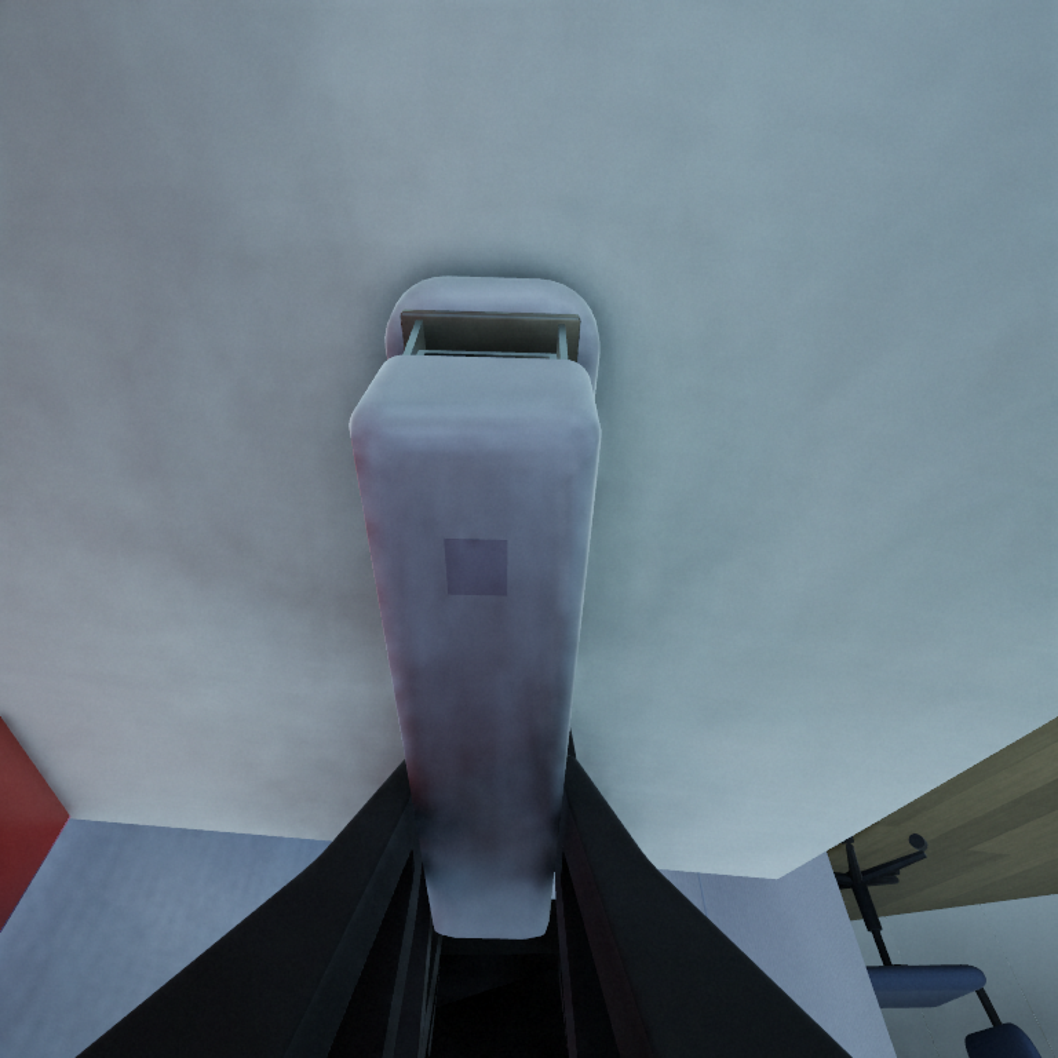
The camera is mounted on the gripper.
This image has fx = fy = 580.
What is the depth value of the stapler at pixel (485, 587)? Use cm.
6 centimeters, roughly.

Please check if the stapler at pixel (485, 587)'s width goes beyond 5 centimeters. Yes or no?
no

